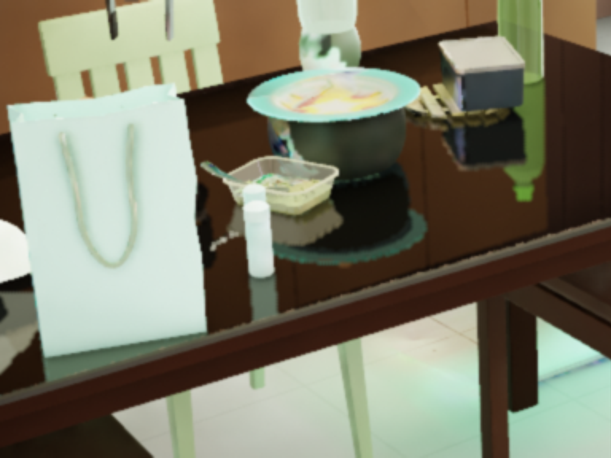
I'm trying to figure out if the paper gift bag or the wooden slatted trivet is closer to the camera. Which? The paper gift bag
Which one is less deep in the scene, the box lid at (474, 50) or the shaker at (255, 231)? The shaker
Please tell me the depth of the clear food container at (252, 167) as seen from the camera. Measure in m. Around 2.45 m
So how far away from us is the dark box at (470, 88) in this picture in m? Around 2.68 m
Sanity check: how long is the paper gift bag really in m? Around 0.29 m
